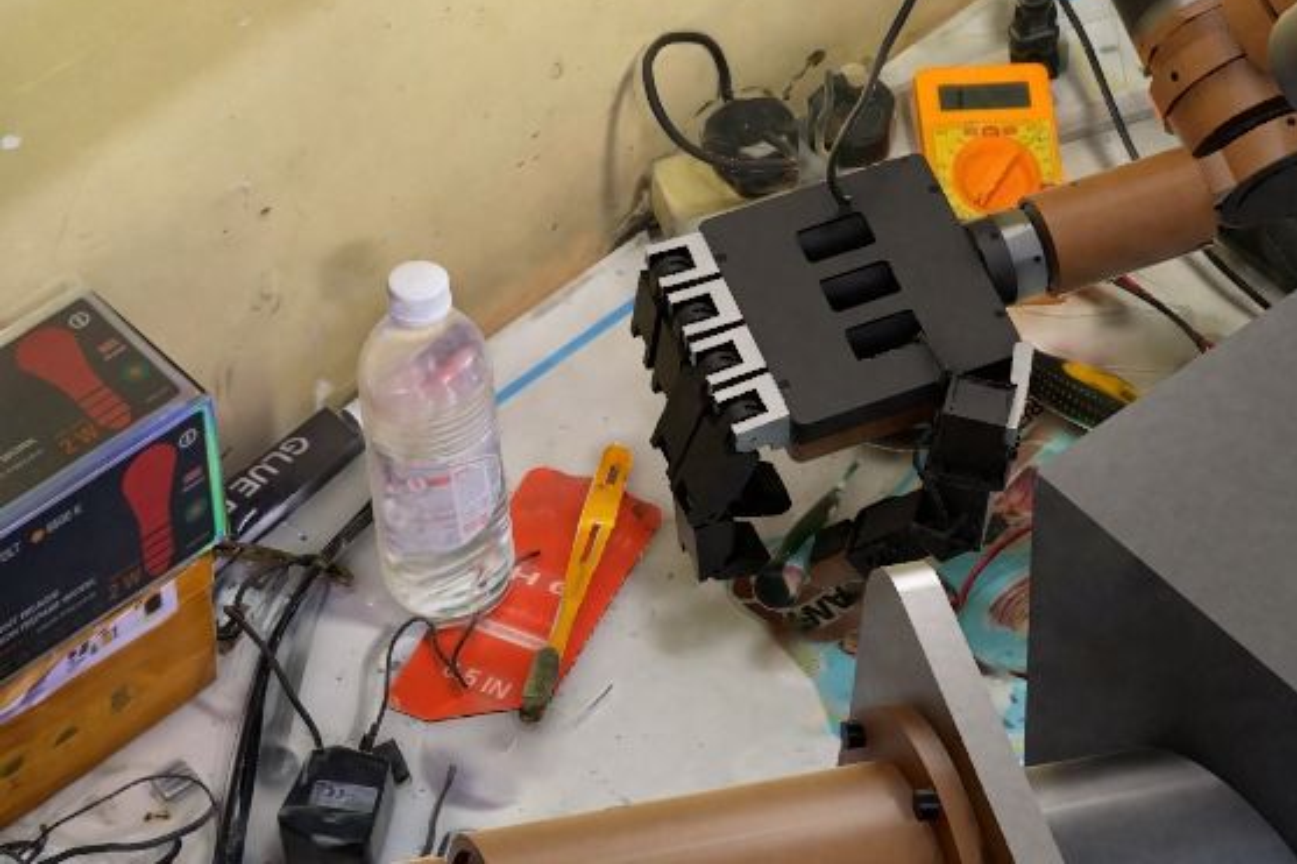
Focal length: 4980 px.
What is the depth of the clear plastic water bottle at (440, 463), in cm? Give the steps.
True span ~ 6.5 cm
Endpoints: (367, 472), (502, 456)
Span in pixels = sqrt((502 - 367)**2 + (472 - 456)**2) = 136 px
Distance = focal length * true span / span in pixels = 4980 * 6.5 / 136 = 238.0 cm
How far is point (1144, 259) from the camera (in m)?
2.378
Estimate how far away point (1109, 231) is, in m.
2.363
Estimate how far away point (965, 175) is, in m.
2.583
